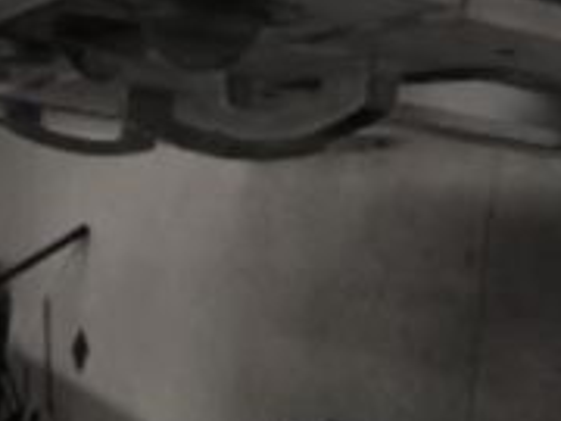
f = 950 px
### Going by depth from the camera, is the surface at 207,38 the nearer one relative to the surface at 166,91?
yes

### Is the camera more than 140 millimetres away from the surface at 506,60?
yes

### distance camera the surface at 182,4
approximately 242 millimetres

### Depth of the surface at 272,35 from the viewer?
approximately 300 millimetres

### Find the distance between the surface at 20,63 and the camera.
approximately 384 millimetres

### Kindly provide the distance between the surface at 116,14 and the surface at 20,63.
approximately 107 millimetres

